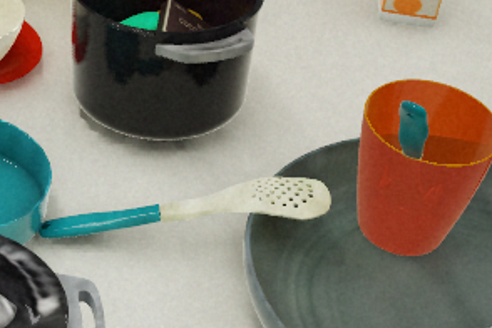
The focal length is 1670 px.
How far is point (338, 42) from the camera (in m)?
1.140
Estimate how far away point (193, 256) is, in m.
0.939
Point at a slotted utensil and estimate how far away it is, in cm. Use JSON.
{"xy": [82, 225], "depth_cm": 92.5}
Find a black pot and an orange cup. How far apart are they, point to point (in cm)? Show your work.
Black pot: pixel (106, 59), depth: about 97.5 cm
Orange cup: pixel (402, 186), depth: about 91.1 cm
Difference in the image plane: about 18.0 cm
Depth difference = 97.5 - 91.1 = 6.4 cm
Total distance = sqrt(difference in the image plane^2 + depth difference^2) = sqrt(18.0^2 + 6.4^2) = 19.1 cm
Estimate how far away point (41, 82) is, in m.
1.052
